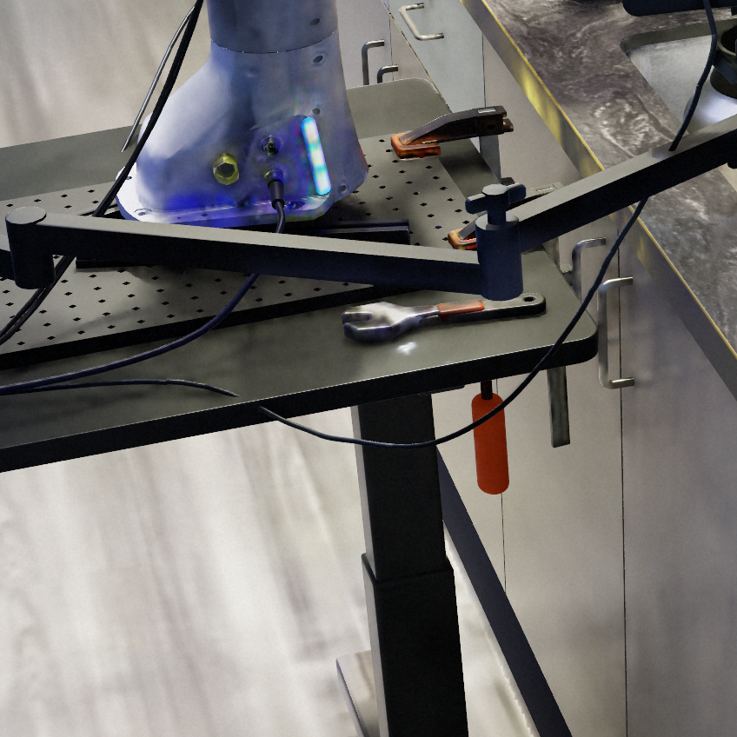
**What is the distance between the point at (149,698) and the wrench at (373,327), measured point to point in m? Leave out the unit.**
1.05

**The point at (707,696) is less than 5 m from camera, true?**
Yep

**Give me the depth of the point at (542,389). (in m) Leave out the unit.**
2.68

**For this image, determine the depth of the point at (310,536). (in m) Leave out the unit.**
3.43

